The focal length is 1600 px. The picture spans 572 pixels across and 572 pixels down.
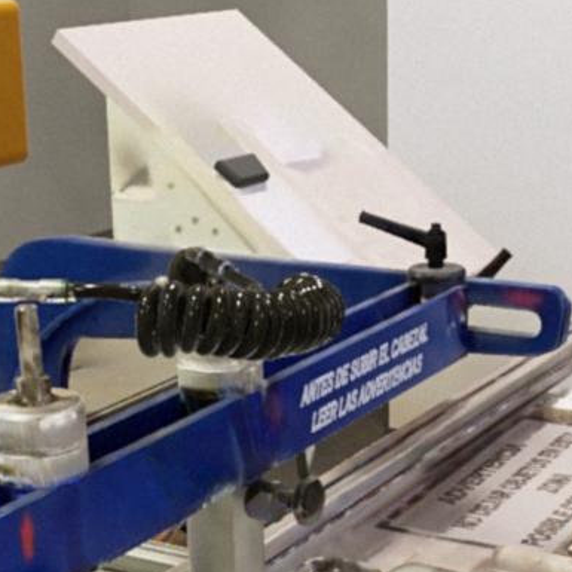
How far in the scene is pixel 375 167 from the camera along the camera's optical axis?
1.701 metres

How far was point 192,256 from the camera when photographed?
108.3cm

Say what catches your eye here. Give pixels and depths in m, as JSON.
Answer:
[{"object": "metal guide rail", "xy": [363, 471], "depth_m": 1.515}]

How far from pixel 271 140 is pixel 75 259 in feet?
0.763

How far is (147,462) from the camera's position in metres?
0.958

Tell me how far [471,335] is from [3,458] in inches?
22.27

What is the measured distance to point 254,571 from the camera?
42.65 inches

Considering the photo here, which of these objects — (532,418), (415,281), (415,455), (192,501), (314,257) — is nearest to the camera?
(192,501)

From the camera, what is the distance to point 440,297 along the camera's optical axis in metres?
1.306

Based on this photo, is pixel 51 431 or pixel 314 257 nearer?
pixel 51 431

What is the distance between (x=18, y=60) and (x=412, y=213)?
649 mm

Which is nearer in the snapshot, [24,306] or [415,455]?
[24,306]

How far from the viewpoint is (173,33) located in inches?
66.11

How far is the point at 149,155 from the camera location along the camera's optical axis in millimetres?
1524

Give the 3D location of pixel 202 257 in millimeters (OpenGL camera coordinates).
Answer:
(-55, 19, -1065)

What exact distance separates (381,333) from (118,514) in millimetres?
338

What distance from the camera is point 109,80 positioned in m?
1.530

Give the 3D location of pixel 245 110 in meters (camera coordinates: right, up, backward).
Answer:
(-0.041, 0.178, -1.635)
